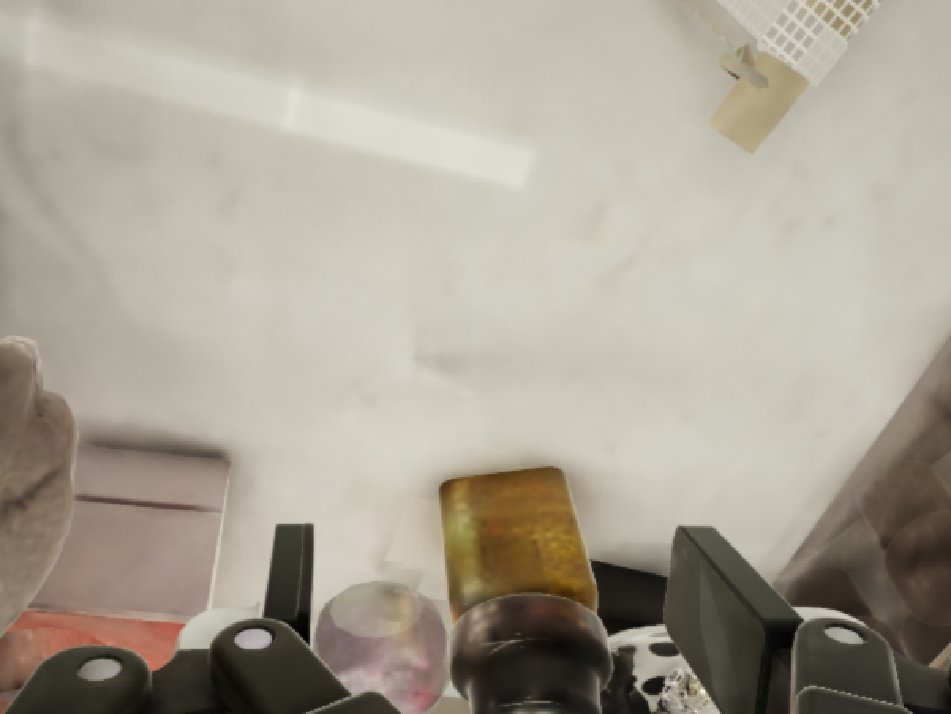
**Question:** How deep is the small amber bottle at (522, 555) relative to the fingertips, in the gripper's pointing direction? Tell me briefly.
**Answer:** 8.2 cm forward.

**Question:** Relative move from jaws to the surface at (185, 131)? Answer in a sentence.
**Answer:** The move is 6.4 cm to the left, 8.0 cm up and 7.2 cm forward.

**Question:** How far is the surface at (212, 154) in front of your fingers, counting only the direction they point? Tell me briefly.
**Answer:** About 7.4 cm.

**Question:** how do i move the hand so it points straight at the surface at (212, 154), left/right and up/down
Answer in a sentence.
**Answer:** Move 5.8 cm to the left and 7.5 cm up to align with the surface at (212, 154).

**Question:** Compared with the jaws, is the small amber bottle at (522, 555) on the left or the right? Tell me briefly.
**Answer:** right

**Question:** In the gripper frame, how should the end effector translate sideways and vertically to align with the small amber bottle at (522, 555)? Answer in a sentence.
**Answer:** Aligning the claw with the small amber bottle at (522, 555) in the tool frame takes 2.6 cm to the right and 4.0 cm down.

